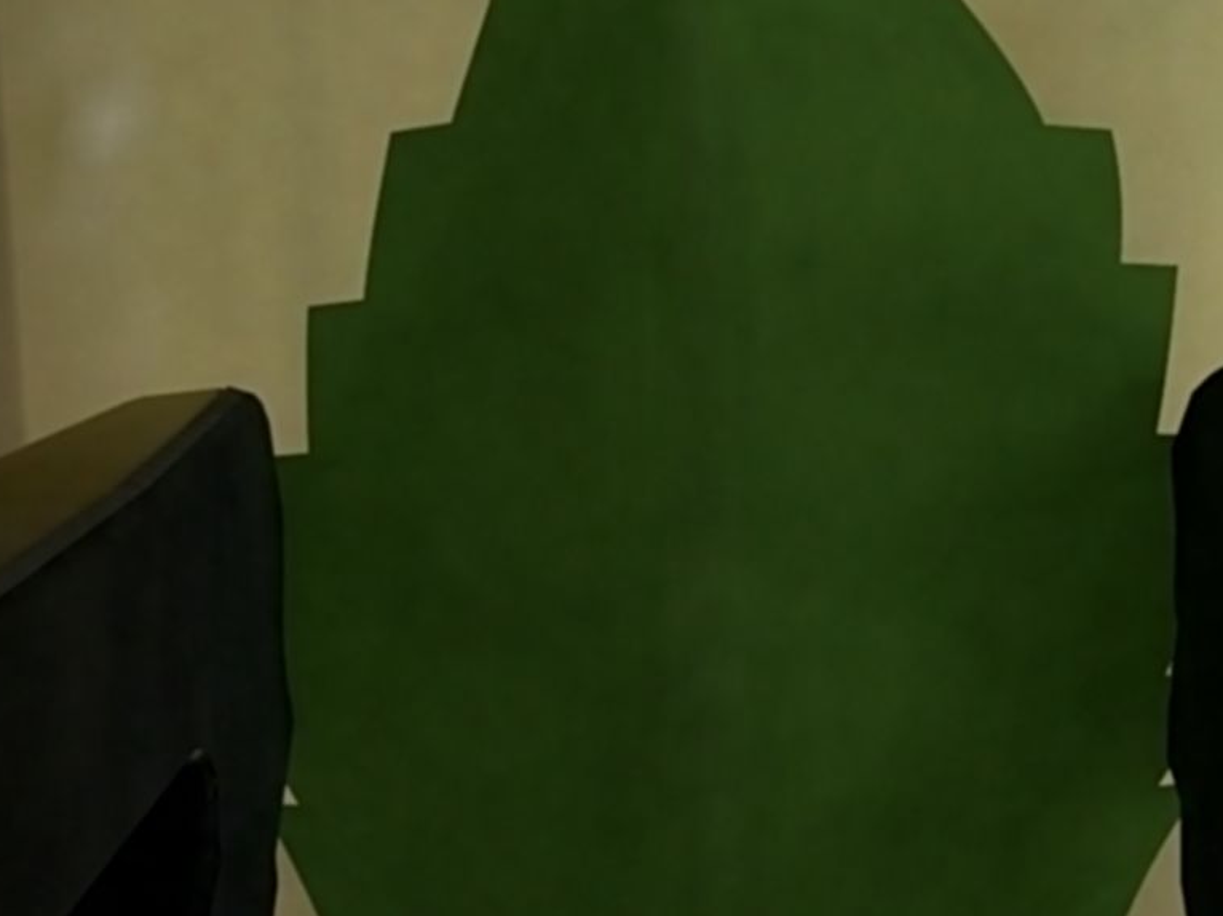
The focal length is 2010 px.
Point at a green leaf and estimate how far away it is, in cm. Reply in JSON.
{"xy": [741, 808], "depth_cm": 7.1}
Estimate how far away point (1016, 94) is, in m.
0.070
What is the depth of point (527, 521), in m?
0.071
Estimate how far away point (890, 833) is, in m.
0.074
